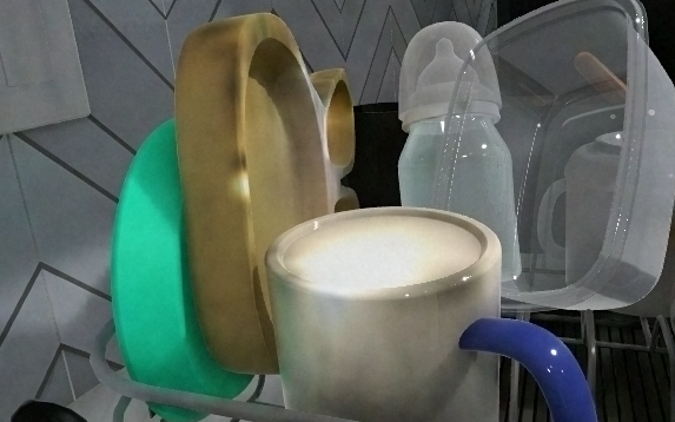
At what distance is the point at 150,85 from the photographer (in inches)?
17.44

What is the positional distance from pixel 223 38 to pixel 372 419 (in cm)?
13.7

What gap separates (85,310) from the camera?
0.405m

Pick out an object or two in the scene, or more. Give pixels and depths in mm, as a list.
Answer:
- clear plastic container (577, 131): 337 mm

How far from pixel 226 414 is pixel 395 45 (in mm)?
750

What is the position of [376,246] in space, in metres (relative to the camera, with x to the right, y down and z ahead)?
(0.014, 0.013, 0.207)

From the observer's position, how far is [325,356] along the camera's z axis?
0.179 m

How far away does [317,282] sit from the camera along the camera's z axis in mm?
184

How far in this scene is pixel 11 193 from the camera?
0.351 m

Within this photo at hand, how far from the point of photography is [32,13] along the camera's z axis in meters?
0.347

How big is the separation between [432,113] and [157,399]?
234mm

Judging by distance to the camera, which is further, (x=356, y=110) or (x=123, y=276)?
(x=356, y=110)

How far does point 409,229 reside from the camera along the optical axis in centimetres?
22.1

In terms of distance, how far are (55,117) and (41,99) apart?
14 mm

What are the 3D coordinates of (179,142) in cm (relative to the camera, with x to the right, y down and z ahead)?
(-5.5, -2.4, 20.1)

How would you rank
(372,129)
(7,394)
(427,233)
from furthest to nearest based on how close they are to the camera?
(372,129) > (7,394) > (427,233)

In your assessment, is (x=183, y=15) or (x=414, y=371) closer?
(x=414, y=371)

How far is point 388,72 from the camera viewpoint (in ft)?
2.732
